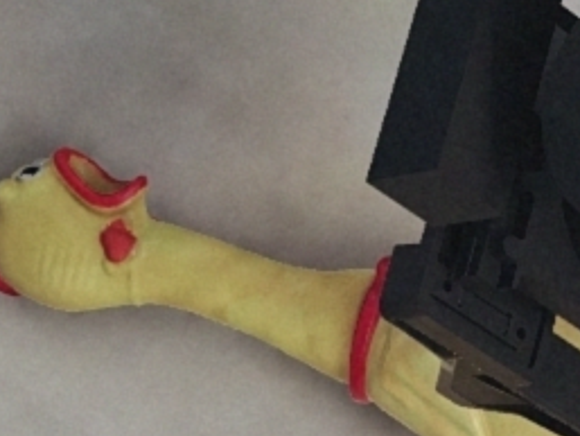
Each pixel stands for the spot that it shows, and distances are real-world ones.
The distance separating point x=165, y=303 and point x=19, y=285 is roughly five centimetres.
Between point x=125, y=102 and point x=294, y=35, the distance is seven centimetres.
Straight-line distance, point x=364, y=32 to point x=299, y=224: eight centimetres.
